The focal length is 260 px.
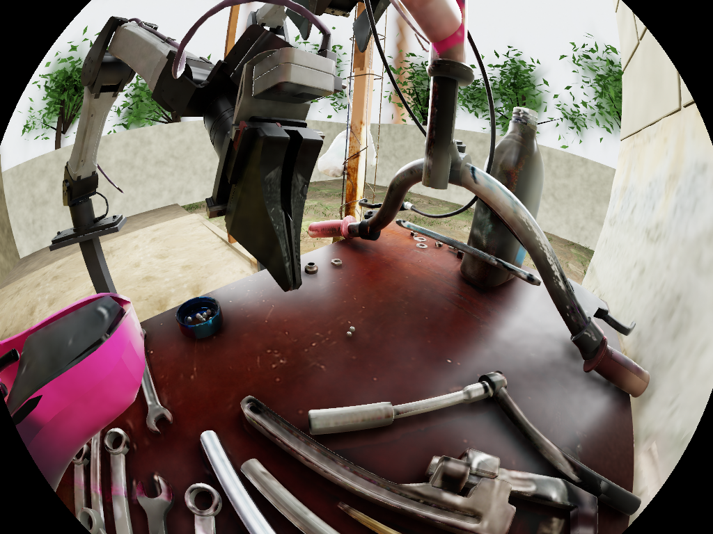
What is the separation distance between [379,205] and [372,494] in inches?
14.97

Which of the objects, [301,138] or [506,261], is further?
[506,261]

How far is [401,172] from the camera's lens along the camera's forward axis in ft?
0.811

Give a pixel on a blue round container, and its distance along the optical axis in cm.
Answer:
(200,327), 17.9 cm

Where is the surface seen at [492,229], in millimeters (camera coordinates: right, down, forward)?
(152, -42, 262)

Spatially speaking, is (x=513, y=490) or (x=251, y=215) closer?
(x=513, y=490)

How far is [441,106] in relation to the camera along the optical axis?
16.1 centimetres

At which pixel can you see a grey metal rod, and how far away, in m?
[278, 497], 0.084 m

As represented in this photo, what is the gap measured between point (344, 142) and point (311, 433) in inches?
42.57

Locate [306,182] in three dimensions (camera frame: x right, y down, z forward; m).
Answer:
(-0.039, -0.066, 0.193)

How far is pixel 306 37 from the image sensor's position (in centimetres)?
24.5

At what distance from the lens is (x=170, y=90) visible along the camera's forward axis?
173 mm

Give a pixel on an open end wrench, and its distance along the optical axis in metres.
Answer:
(150, 393), 0.123 metres

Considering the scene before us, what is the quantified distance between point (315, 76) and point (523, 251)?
0.312m

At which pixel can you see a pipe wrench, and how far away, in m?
[485,509], 0.077 m

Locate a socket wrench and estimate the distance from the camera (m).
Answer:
[352, 420], 0.127 m

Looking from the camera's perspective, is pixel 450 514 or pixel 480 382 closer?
pixel 450 514

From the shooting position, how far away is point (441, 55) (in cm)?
14.1

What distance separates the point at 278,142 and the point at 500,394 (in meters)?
0.227

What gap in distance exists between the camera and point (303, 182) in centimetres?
19.0

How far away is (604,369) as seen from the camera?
142 millimetres

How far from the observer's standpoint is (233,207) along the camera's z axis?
0.188 meters
